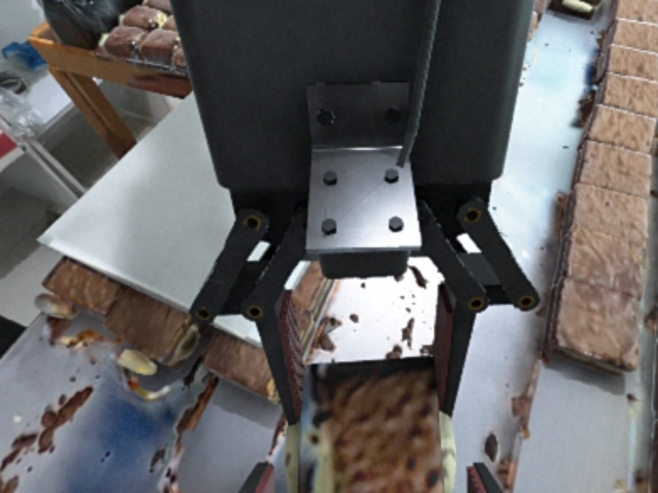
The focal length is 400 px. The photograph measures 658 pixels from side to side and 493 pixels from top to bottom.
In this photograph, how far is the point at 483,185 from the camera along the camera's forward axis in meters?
0.129

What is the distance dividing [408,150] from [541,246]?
0.286 m

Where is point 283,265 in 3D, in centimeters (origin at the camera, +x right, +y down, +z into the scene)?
(-1.4, 0.7, 14.5)

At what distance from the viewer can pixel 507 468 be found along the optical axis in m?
0.255

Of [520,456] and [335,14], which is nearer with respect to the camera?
[335,14]

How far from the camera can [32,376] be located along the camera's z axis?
0.327 m

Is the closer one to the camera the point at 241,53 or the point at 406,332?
the point at 241,53

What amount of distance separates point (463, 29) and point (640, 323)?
0.312 m

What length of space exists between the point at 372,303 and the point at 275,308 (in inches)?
6.88

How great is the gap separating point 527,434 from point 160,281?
0.285 m

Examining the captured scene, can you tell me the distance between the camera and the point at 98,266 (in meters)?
0.324

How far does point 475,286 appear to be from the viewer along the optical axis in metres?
0.145

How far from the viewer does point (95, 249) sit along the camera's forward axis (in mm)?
332

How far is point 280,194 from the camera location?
0.136 m

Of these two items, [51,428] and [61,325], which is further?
[61,325]

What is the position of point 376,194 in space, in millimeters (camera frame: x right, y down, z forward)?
(14, -13, 102)

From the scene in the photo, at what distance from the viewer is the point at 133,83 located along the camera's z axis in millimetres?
747
